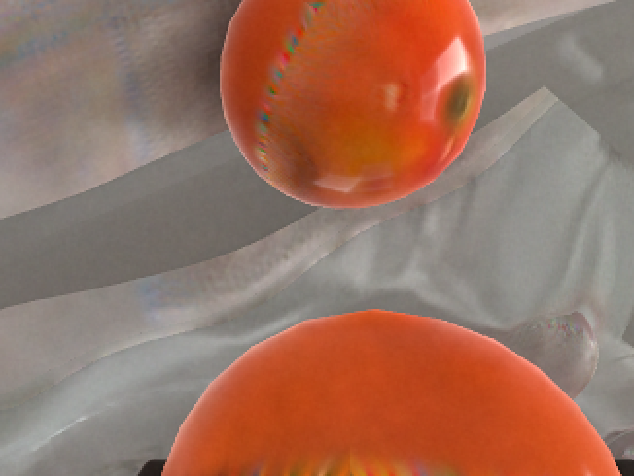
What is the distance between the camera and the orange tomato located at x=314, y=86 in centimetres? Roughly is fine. 16
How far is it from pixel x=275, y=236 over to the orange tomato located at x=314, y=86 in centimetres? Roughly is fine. 5
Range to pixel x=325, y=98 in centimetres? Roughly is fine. 16
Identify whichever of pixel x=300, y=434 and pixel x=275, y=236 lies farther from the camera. pixel x=275, y=236
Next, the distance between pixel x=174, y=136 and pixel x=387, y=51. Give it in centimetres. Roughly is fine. 5
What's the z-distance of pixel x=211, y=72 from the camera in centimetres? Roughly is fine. 19
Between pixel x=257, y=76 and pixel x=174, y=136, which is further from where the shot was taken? pixel x=174, y=136
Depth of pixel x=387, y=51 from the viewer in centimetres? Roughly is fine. 16
